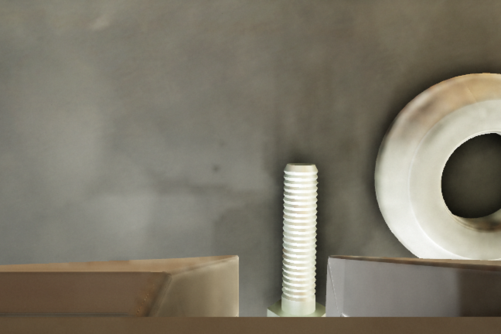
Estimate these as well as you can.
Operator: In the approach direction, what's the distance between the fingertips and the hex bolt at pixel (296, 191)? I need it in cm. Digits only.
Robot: 2.4
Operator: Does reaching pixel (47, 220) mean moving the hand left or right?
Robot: left
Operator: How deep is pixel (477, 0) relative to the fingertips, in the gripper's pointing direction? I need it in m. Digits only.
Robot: 0.033
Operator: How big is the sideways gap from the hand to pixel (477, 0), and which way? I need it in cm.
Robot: right 4.8
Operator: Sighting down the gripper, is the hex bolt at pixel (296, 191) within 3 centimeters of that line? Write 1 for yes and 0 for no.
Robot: 1
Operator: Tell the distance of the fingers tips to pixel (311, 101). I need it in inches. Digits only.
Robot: 1.9
